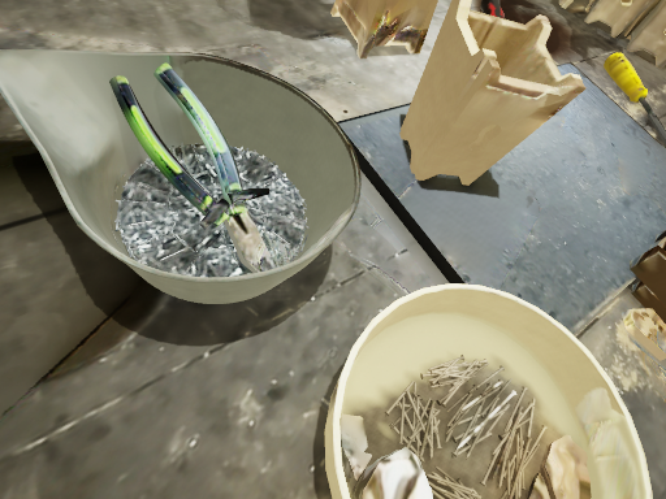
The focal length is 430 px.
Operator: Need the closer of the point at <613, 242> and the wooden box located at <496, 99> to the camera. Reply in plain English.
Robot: Comparing the point at <613, 242> and the wooden box located at <496, 99>, the smaller distance from the camera belongs to the wooden box located at <496, 99>.
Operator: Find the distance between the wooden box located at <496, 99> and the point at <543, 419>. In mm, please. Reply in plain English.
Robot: The actual distance between the wooden box located at <496, 99> and the point at <543, 419> is close to 293 mm.
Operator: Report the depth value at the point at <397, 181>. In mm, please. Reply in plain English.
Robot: The point at <397, 181> sits 493 mm from the camera.
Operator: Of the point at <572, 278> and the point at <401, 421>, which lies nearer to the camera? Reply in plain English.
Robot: Between the point at <401, 421> and the point at <572, 278>, the nearer to the camera turns out to be the point at <401, 421>.
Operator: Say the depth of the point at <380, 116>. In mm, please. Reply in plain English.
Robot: From the lens, the point at <380, 116> is about 545 mm away.
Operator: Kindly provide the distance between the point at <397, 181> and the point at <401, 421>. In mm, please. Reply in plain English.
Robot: The vector from the point at <397, 181> to the point at <401, 421> has a length of 263 mm.
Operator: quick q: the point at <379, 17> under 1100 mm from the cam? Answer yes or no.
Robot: Yes
